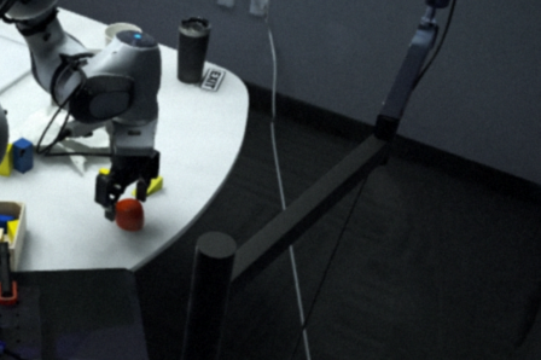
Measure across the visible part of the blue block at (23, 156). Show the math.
True size ≈ 7.1 cm
Endpoints: (22, 137), (24, 173)
Size in the image = sqrt((24 - 22)^2 + (173 - 137)^2) = 36 px
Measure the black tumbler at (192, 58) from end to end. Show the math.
True size ≈ 15.6 cm
Endpoints: (192, 84), (194, 15)
Size in the image = sqrt((194 - 192)^2 + (84 - 15)^2) = 69 px
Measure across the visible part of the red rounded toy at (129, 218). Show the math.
True size ≈ 6.2 cm
Endpoints: (129, 198), (129, 230)
Size in the image = 230 - 198 = 32 px
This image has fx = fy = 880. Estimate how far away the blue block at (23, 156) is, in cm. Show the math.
Distance from the camera = focal length * true size / size in the image = 880 * 7.1 / 36 = 173.6 cm
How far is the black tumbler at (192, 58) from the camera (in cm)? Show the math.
Distance from the camera = focal length * true size / size in the image = 880 * 15.6 / 69 = 199.0 cm
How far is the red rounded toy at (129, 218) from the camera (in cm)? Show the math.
Distance from the camera = focal length * true size / size in the image = 880 * 6.2 / 32 = 170.5 cm
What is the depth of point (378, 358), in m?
2.389
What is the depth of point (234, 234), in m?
2.748
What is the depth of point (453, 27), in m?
2.758
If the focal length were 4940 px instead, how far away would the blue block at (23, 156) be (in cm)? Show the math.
Distance from the camera = focal length * true size / size in the image = 4940 * 7.1 / 36 = 974.3 cm
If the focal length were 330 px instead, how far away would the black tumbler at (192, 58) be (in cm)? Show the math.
Distance from the camera = focal length * true size / size in the image = 330 * 15.6 / 69 = 74.6 cm
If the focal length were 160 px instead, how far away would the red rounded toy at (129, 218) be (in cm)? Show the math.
Distance from the camera = focal length * true size / size in the image = 160 * 6.2 / 32 = 31.0 cm
